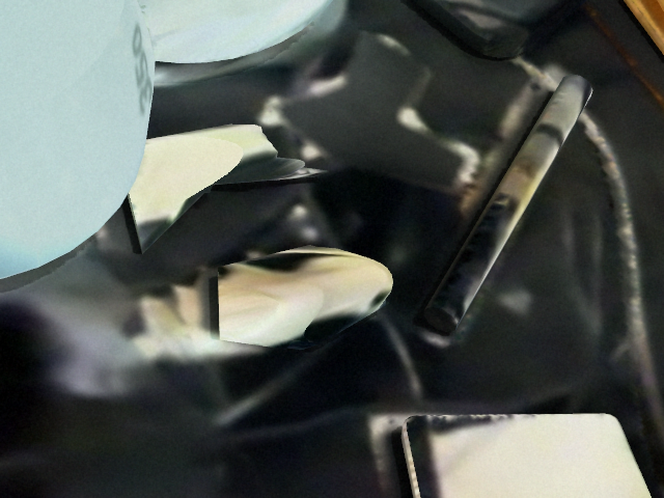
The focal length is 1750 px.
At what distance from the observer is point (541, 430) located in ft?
1.18

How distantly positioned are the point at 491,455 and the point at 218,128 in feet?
0.34

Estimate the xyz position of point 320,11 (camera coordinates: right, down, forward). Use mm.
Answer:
(-3, -57, 419)

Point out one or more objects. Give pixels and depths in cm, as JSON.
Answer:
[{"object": "pen", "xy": [449, 308], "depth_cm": 37.2}]

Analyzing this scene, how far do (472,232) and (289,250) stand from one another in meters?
0.04

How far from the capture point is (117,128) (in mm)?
360

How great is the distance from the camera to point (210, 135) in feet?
1.30

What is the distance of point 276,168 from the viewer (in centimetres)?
39.2

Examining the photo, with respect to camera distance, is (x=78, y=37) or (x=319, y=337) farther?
(x=319, y=337)

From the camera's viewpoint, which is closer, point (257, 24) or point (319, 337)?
point (319, 337)

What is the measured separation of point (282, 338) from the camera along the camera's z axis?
37.1 cm

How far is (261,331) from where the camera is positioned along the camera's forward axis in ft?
1.21

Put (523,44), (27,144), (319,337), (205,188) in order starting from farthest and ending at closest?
(523,44), (205,188), (319,337), (27,144)

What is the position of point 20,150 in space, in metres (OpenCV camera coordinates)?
(-0.061, -0.019, 0.343)

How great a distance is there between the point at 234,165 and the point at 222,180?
1.4 centimetres

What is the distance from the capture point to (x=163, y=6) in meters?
0.39

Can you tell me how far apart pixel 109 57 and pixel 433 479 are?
10.6 cm

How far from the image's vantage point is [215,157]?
38.4cm
